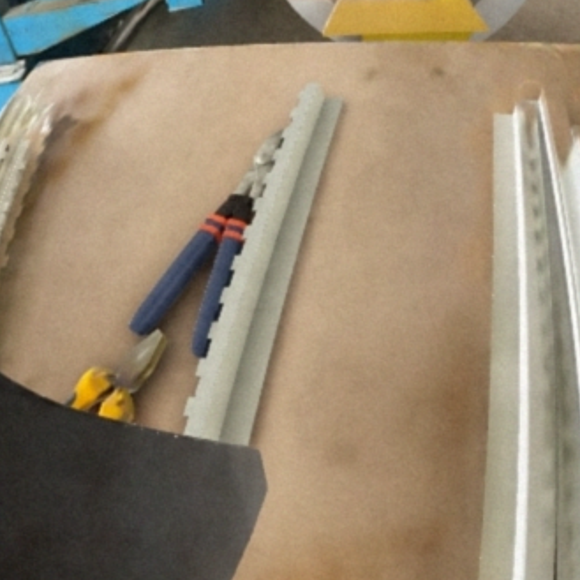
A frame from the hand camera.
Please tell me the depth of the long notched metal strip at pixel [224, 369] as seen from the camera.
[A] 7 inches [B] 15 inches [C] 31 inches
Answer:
B
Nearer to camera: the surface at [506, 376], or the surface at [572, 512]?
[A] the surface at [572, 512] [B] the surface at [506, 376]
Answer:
A
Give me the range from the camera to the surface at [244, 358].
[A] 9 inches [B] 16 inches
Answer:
B
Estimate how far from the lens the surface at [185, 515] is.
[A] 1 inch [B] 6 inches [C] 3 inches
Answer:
C
